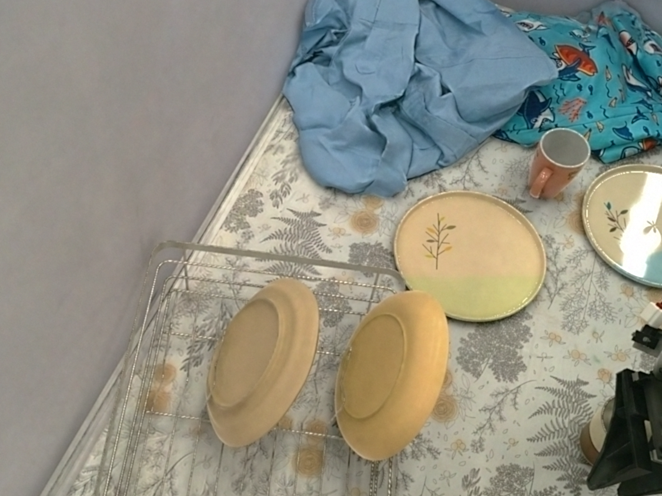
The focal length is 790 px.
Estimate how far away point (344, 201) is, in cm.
113.5
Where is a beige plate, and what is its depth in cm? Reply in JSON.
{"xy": [454, 256], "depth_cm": 109.0}
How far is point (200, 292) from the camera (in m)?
1.021
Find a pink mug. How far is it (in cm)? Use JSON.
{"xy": [552, 176], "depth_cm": 109.4}
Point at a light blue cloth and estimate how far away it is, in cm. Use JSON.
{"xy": [441, 54], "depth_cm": 123.1}
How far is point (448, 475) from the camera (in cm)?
94.9
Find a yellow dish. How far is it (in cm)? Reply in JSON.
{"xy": [381, 413], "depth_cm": 83.9}
